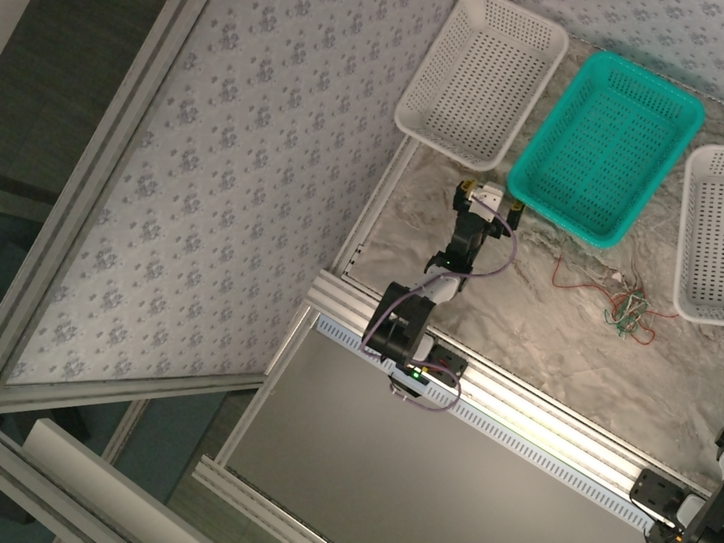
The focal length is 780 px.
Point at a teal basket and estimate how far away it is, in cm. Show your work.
Pixel: (691, 108)
Edges: (554, 222), (655, 75)
Span in the image = √((655 - 554)² + (222 - 75)²) = 178 px
True span ≈ 36.1 cm
Distance = focal length × true span / span in the image = 780 × 36.1 / 178 = 158.2 cm
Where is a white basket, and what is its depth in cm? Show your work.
Pixel: (705, 313)
Edges: (698, 147), (698, 323)
Span in the image = 323 - 147 = 176 px
True span ≈ 34.6 cm
Distance = focal length × true span / span in the image = 780 × 34.6 / 176 = 153.3 cm
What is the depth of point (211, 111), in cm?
111.4
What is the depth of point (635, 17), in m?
1.511
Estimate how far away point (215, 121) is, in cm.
113.5
